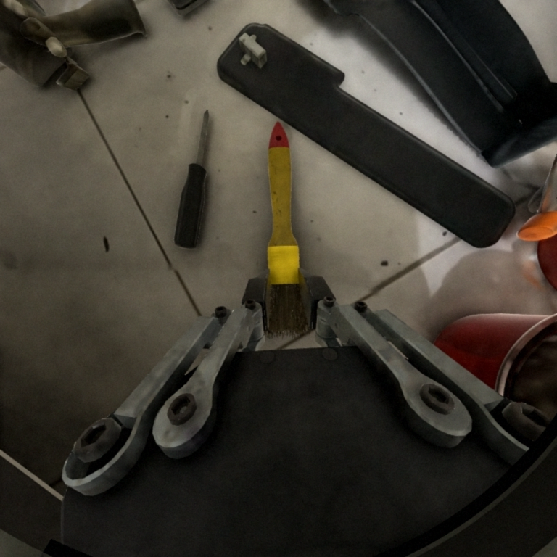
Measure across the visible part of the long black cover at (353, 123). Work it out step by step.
Actual size ≈ 33.6 cm
Endpoints: (230, 42), (508, 225)
Size in pixels = √((508 − 230)² + (225 − 42)²) = 333 px
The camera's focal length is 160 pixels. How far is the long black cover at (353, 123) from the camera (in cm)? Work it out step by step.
Distance = focal length × actual size ÷ size in pixels = 160 × 33.6 ÷ 333 = 16.1 cm
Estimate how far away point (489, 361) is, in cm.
11.0
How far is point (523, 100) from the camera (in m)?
0.160
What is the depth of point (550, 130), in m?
0.130
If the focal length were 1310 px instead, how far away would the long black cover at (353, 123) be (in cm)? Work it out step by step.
Distance = focal length × actual size ÷ size in pixels = 1310 × 33.6 ÷ 333 = 132.2 cm
